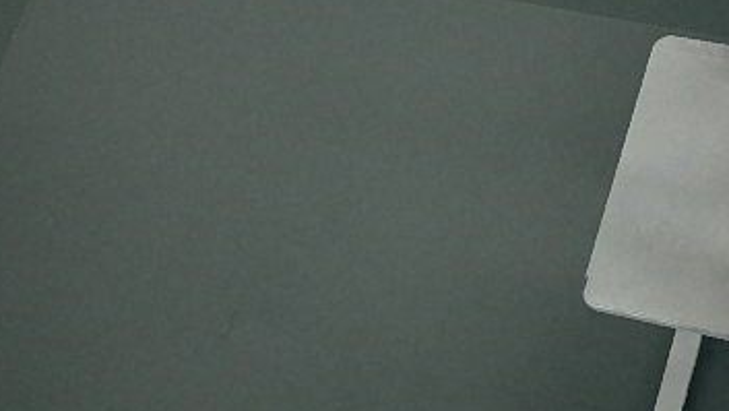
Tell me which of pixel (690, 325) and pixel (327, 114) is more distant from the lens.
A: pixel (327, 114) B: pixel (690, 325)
A
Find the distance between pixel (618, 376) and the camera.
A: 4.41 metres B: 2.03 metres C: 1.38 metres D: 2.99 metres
A
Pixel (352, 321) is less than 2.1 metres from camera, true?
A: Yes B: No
B
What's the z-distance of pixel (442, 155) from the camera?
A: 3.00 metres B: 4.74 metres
B
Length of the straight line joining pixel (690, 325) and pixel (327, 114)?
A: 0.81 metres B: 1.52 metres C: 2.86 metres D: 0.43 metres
B
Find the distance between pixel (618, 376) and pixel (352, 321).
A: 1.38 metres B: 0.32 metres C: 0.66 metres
C
